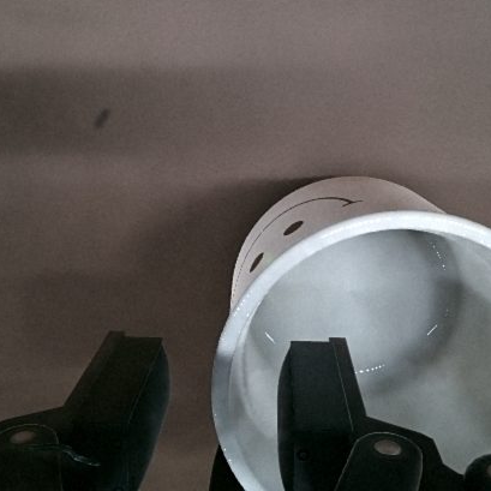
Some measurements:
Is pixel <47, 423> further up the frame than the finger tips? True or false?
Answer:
false
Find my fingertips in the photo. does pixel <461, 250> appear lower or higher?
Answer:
higher
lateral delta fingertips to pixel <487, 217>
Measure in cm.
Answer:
9.4cm to the right
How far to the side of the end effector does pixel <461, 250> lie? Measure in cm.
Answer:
7.4cm to the right
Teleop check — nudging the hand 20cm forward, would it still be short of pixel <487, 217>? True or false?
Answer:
false
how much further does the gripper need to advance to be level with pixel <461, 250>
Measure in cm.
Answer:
4.5cm
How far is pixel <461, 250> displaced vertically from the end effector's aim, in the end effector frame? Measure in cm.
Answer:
2.1cm up
